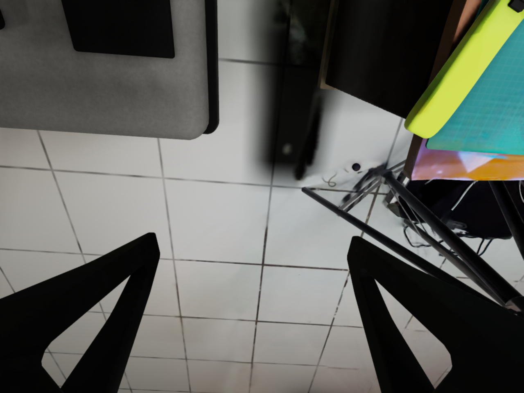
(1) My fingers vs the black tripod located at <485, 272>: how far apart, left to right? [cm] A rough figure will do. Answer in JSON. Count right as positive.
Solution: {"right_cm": 31}
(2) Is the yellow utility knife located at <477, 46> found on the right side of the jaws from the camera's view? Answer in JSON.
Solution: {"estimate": true}
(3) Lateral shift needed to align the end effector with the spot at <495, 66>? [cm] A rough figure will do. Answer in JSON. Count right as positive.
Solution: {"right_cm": 18}
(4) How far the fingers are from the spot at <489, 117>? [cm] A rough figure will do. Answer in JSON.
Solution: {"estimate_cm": 22}
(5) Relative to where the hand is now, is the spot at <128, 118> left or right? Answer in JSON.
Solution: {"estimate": "left"}
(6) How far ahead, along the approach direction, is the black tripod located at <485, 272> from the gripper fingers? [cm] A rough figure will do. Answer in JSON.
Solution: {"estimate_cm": 15}
